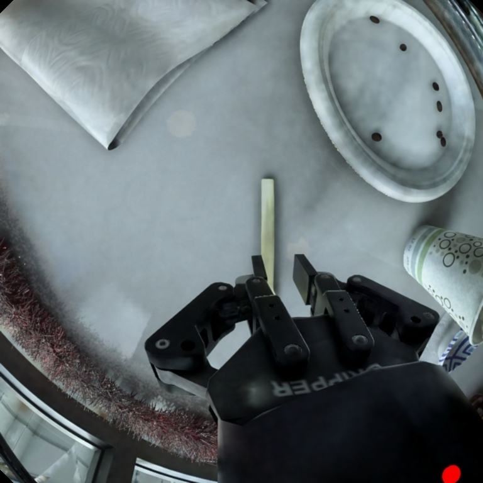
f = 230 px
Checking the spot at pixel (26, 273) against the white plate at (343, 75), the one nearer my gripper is the white plate at (343, 75).
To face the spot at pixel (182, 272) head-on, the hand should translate 8 cm to the left and 1 cm down.
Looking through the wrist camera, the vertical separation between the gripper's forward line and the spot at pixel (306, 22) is 20 cm up.
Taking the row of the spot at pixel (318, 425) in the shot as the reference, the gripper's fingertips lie above it.
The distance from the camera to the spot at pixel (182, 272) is 19 cm.
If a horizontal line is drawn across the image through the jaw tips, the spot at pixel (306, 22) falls above it.
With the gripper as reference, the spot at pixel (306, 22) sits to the right.
